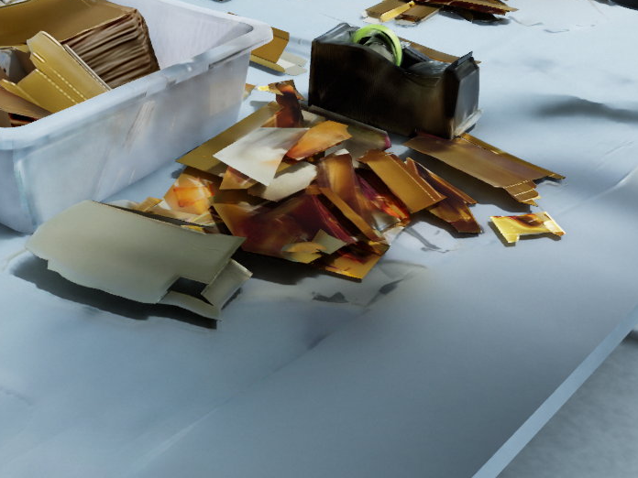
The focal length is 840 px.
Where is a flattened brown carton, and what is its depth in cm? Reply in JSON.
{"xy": [492, 158], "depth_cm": 71.7}
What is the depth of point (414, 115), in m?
0.751
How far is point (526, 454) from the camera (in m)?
1.467
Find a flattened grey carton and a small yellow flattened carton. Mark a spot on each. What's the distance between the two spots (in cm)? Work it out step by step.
Flattened grey carton: at (139, 258), depth ~ 57.1 cm
Small yellow flattened carton: at (522, 227), depth ~ 63.5 cm
Difference in the image plane ~ 28.6 cm
Depth difference = 63.5 - 57.1 = 6.4 cm
Total distance = sqrt(difference in the image plane**2 + depth difference**2) = sqrt(28.6**2 + 6.4**2) = 29.3 cm
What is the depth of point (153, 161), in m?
0.708
